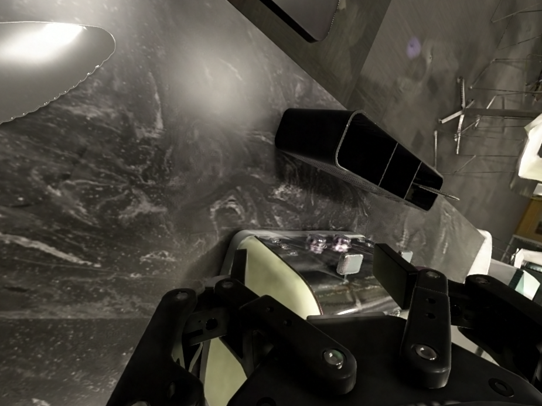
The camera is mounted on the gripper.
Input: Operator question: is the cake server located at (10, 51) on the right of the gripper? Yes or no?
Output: no
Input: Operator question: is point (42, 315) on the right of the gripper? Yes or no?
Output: no
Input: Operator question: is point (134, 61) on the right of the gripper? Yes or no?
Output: no
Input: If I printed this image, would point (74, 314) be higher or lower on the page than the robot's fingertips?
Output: In the image, point (74, 314) appears lower than the robot's fingertips.
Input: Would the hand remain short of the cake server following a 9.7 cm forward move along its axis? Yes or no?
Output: no
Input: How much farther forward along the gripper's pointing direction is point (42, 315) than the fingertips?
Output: 7.3 cm ahead.
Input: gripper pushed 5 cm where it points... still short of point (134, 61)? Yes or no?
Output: yes
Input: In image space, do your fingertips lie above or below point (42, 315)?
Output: The fingertips appear above point (42, 315) in the photo.
